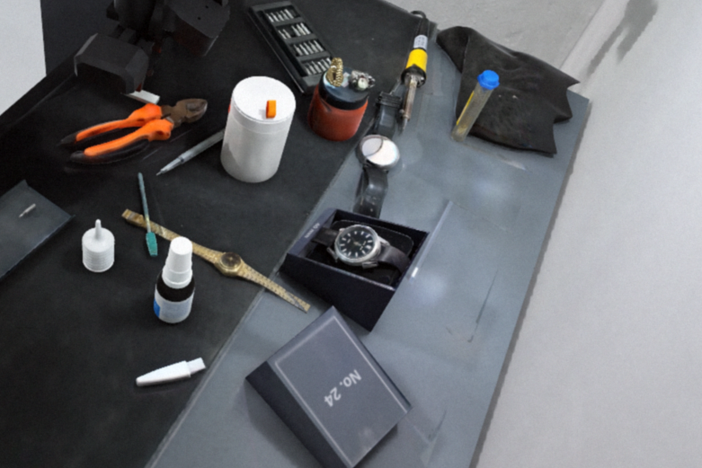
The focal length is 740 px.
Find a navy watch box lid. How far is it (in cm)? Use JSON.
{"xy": [325, 360], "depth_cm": 62.3}
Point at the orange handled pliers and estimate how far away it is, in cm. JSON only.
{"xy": [153, 129], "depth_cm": 79.2}
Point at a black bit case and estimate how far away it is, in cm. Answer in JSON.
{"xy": [286, 19], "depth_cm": 95.4}
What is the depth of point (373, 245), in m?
0.68
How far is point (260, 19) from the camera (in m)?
0.94
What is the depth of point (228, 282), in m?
0.71
